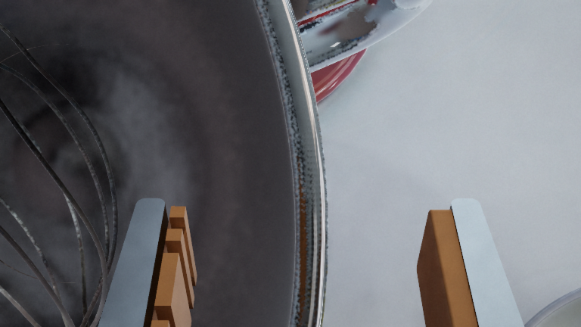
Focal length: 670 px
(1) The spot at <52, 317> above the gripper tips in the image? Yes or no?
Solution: No.
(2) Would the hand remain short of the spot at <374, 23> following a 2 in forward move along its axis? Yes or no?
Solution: Yes.
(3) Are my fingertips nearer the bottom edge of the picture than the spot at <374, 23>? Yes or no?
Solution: Yes.
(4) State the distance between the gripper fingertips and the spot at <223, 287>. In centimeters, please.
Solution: 15.7 cm.
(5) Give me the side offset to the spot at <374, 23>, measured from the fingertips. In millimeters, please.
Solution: Right by 26 mm.
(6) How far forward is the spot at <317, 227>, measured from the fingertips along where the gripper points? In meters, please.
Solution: 0.005 m.
